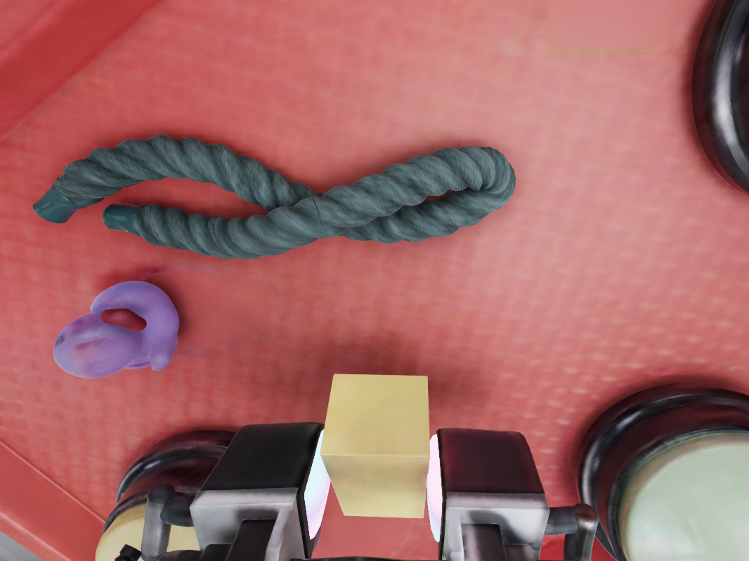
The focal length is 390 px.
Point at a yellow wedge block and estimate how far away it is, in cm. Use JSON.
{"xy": [362, 420], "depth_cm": 11.4}
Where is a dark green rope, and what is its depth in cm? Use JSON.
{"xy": [417, 219], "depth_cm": 11.9}
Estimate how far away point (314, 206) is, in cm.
10.6
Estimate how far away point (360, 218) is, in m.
0.109
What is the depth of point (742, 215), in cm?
13.0
